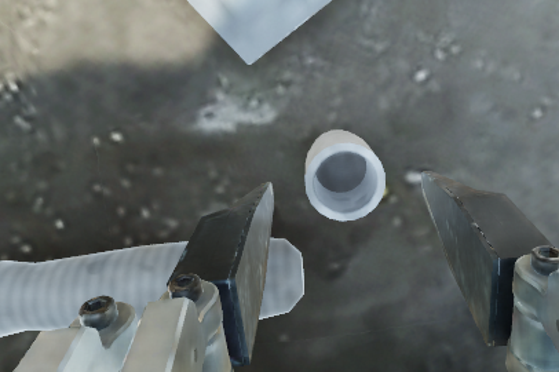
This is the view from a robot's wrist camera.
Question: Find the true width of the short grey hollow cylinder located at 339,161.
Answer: Approx. 2.6 cm

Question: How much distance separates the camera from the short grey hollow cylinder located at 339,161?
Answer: Approx. 16.8 cm

